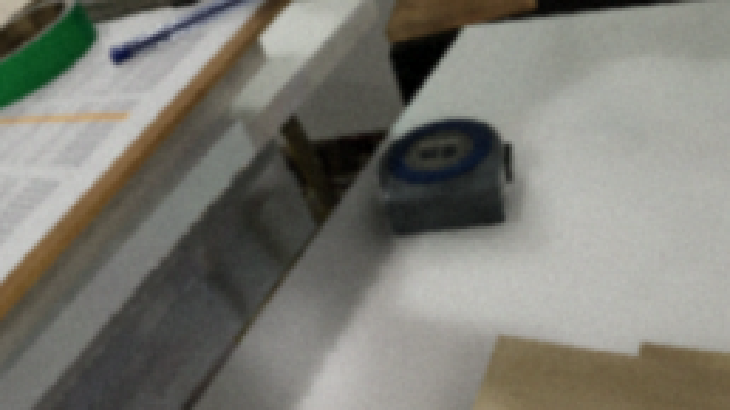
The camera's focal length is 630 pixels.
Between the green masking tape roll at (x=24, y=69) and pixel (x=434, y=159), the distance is 8.9 inches.
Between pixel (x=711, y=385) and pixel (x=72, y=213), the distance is 8.4 inches.
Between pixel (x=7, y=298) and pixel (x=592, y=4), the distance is 23.4 inches.
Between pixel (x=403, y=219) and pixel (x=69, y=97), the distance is 7.4 inches.
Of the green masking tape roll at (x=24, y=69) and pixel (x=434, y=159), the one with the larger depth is pixel (x=434, y=159).
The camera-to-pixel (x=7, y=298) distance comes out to 6.9 inches.
